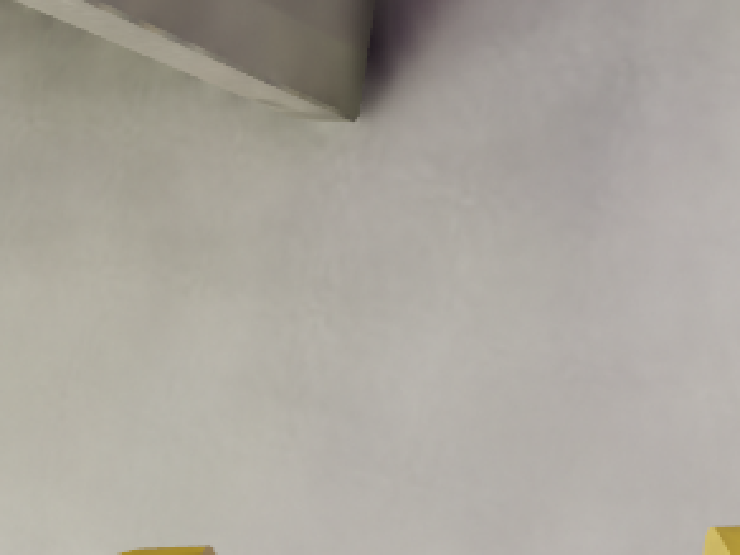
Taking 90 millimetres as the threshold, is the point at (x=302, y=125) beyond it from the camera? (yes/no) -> Yes.
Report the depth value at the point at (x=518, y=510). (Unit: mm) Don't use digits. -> Two hundred millimetres.
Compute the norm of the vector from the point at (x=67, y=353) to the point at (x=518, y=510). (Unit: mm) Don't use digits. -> Eighty-two millimetres.
